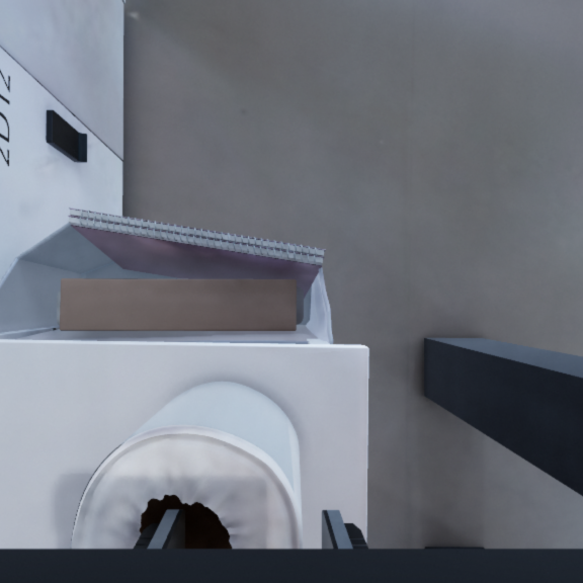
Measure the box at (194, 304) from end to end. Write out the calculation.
Physical size: about 27.2 cm
Edges: (59, 304), (296, 304)
Size in pixels = 296 - 59 = 237 px
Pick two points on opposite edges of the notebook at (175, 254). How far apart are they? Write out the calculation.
Physical size: about 29.4 cm
Edges: (88, 240), (315, 277)
Size in pixels = sqrt((315 - 88)^2 + (277 - 240)^2) = 230 px
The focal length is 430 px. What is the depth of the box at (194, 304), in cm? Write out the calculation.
Depth = focal length * physical size / size in pixels = 430 * 27.2 / 237 = 49.4 cm
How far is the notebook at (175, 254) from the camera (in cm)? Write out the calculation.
Depth = focal length * physical size / size in pixels = 430 * 29.4 / 230 = 55.0 cm
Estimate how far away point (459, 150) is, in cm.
104.2
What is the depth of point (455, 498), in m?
1.03
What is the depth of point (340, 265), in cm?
103.9
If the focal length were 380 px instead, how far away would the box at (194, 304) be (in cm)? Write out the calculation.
Depth = focal length * physical size / size in pixels = 380 * 27.2 / 237 = 43.6 cm
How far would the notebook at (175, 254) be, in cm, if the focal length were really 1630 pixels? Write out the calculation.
Depth = focal length * physical size / size in pixels = 1630 * 29.4 / 230 = 208.4 cm
